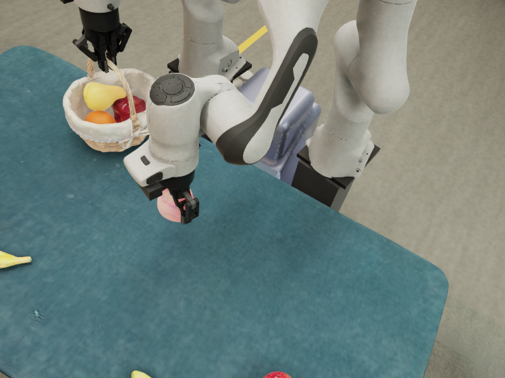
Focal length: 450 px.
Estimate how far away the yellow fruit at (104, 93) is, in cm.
109.0
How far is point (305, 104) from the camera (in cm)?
139.5
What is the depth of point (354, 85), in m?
1.013
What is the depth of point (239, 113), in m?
0.752
